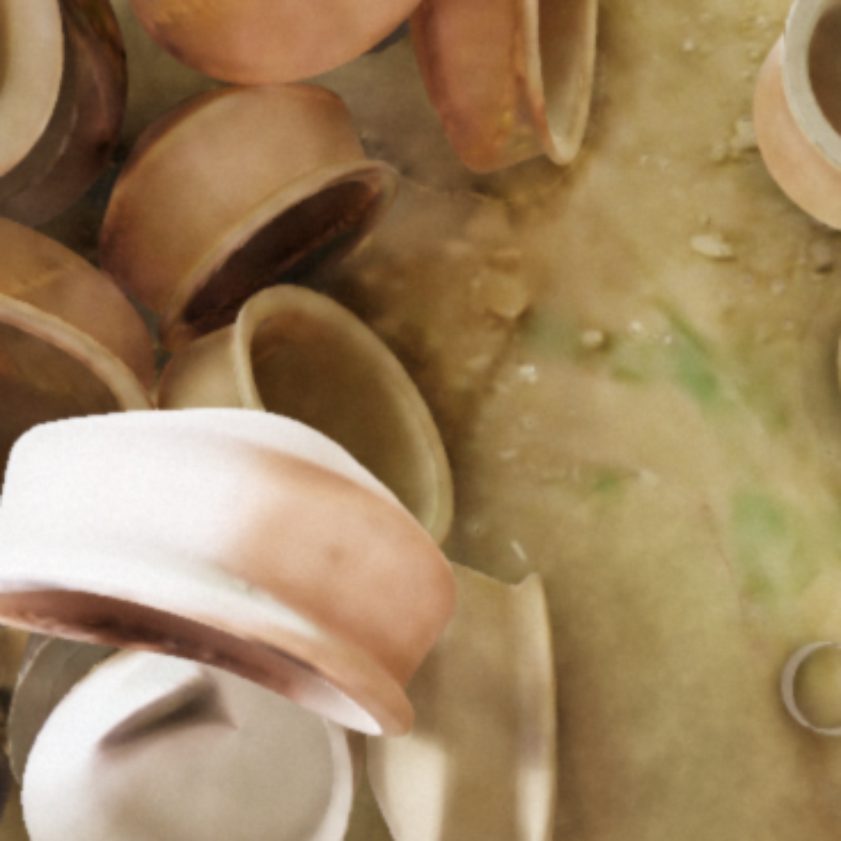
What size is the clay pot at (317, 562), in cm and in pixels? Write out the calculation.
Actual span ≈ 12.5 cm
Edge pixels: (4, 479), (454, 613)
Apparent span = √((454 − 4)² + (613 − 479)²) = 470 px
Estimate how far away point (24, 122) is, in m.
0.25
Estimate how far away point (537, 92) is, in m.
0.32
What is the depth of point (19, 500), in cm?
19.5
